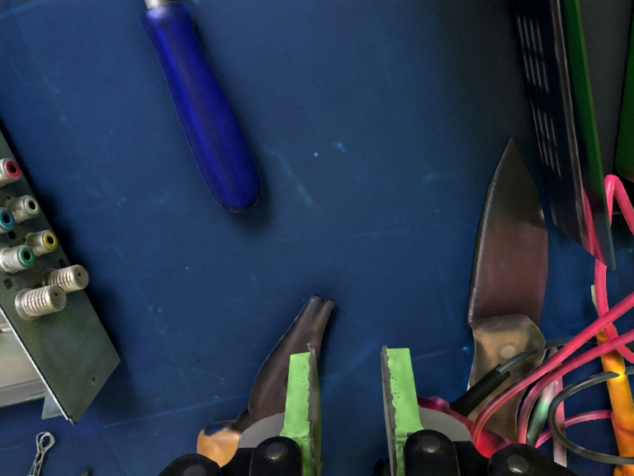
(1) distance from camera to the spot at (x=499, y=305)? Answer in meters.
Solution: 0.193
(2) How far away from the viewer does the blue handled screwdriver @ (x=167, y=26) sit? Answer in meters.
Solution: 0.148
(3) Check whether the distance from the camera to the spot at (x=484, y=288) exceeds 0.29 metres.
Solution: no
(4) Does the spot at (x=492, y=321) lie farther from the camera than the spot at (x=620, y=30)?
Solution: yes
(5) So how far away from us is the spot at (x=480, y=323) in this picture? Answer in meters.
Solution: 0.193
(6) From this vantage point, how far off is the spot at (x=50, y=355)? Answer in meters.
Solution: 0.173
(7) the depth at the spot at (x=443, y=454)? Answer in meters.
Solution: 0.106
